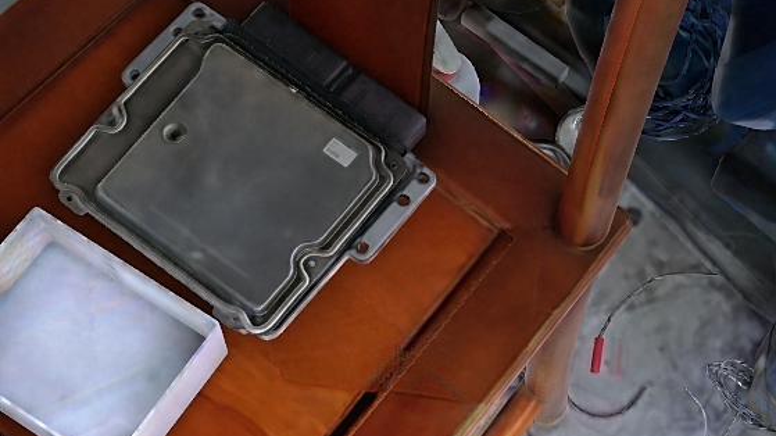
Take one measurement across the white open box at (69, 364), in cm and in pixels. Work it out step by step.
Real span ~ 11.1 cm
Opposite edges: (28, 428), (134, 267)
Span in the image = sqrt((134 - 28)**2 + (428 - 267)**2) = 193 px
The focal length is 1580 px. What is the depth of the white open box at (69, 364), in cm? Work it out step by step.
Depth = focal length * real span / span in the image = 1580 * 11.1 / 193 = 90.9 cm
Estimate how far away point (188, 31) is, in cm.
102.9
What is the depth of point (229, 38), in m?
1.026
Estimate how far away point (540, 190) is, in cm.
101.5
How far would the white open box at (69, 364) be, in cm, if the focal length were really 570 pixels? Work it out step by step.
Depth = focal length * real span / span in the image = 570 * 11.1 / 193 = 32.8 cm
